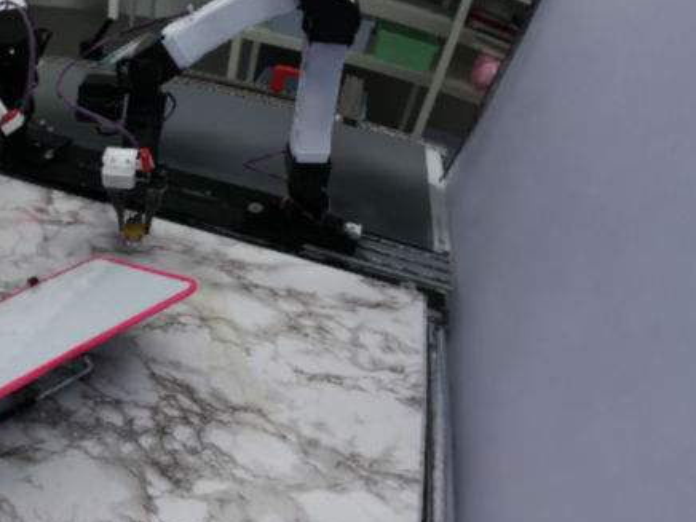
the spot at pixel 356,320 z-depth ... 28.8 inches
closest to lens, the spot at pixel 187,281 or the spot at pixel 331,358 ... The spot at pixel 187,281
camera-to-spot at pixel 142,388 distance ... 21.3 inches
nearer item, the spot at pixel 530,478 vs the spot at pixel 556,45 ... The spot at pixel 530,478
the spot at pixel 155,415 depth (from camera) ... 20.5 inches
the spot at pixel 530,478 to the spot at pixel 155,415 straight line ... 16.8 inches
